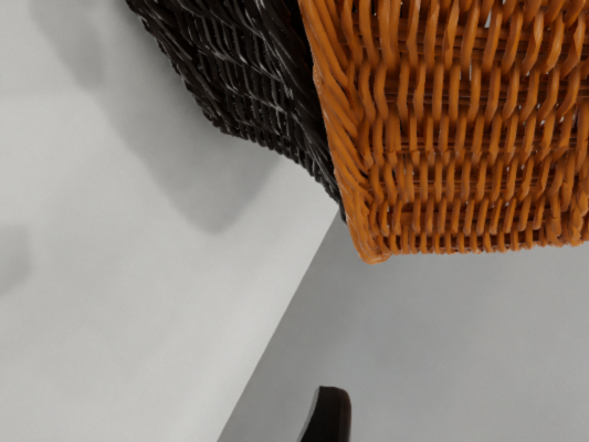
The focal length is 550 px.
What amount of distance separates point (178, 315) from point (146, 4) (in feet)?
0.565

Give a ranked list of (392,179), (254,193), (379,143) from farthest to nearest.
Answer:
(254,193) > (392,179) > (379,143)

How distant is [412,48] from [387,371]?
0.301m

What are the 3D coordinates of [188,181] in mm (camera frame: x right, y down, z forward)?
(-57, -21, 297)

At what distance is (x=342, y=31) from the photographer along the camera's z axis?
0.156 meters

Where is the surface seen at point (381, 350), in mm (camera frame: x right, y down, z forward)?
(66, 98, 414)

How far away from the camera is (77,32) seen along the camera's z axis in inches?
8.57

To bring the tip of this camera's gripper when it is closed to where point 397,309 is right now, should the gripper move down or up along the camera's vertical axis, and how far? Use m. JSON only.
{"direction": "down", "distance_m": 0.028}

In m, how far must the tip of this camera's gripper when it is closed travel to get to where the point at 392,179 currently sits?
0.112

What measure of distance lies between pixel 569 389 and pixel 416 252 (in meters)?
0.193

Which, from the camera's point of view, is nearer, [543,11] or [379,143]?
[543,11]

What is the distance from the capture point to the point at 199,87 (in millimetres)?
261

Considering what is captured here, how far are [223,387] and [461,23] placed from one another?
0.304 meters

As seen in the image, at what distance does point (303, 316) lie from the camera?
0.449m

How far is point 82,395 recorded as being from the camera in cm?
27.0

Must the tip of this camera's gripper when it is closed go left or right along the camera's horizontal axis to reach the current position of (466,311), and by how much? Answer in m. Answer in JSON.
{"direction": "right", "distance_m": 0.081}

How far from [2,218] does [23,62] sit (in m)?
0.059

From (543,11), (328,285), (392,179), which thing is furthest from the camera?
(328,285)

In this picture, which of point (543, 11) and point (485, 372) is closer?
point (543, 11)

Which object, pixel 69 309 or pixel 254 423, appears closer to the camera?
pixel 69 309

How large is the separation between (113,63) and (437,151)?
14.1cm

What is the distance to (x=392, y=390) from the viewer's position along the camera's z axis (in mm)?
396

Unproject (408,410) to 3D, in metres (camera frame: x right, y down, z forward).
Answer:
(0.080, 0.133, 0.386)

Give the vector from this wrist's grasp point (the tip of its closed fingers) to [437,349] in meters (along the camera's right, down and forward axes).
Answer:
(0.056, 0.053, 0.290)

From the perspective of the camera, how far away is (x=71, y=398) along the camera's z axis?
0.264 m

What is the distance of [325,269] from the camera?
1.531 ft

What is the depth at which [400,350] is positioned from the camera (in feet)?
1.346
